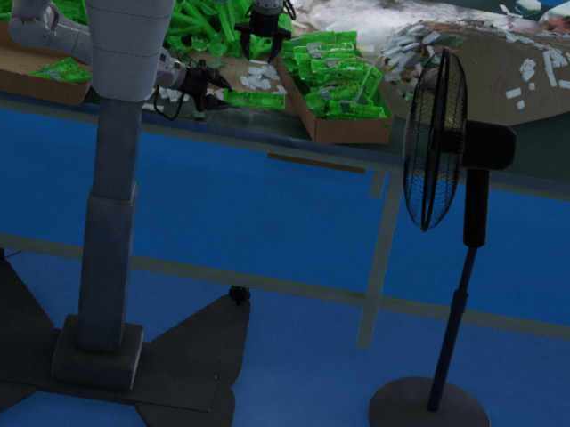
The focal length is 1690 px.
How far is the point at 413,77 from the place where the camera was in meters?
4.631

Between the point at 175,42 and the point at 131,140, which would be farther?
the point at 175,42

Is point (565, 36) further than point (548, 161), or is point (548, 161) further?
point (565, 36)

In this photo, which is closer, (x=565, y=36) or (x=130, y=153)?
(x=130, y=153)

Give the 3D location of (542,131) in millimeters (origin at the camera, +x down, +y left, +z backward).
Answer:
(-228, -713, -4690)

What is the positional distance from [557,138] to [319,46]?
2.302 feet

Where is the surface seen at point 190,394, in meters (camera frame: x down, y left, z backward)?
(0.494, 0.258, -4.613)

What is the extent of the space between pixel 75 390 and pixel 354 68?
1155mm

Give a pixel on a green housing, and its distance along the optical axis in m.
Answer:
(229, 96), 4.503 m

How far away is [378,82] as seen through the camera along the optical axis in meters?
4.525

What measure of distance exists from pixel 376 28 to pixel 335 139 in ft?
1.907

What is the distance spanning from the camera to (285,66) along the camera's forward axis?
15.168 feet

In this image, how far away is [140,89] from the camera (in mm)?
4122

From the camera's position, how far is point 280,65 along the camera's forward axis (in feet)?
15.355

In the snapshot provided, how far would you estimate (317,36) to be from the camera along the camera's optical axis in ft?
15.335

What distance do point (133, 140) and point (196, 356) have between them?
801mm

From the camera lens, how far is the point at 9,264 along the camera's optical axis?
5.001 m

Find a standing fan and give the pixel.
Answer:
(407, 411)

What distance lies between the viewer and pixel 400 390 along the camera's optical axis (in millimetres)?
4776
